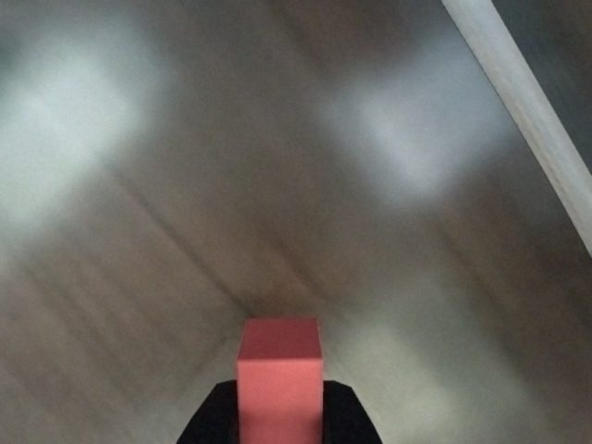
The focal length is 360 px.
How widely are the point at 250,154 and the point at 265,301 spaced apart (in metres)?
0.071

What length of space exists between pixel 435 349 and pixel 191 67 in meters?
0.178

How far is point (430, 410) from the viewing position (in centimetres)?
19.0

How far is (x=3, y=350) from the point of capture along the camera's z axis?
17.9 cm

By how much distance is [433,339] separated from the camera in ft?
0.594

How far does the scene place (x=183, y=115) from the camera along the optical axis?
15.5 cm

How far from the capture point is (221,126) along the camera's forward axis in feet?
0.514

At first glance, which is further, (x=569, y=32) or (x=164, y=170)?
(x=164, y=170)

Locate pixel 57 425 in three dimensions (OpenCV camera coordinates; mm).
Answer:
(-127, 108, 189)

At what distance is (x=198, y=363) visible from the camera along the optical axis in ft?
0.597

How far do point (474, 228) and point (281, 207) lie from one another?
0.092 m

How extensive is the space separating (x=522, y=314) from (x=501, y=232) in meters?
0.045

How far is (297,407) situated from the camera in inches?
4.73

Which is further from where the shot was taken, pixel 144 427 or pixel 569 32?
pixel 144 427

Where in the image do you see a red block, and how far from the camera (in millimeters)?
(269, 357), 117 millimeters

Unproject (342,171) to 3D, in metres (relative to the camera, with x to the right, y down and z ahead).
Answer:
(0.021, -0.023, 0.162)

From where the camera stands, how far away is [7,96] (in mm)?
153

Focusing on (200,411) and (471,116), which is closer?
(200,411)
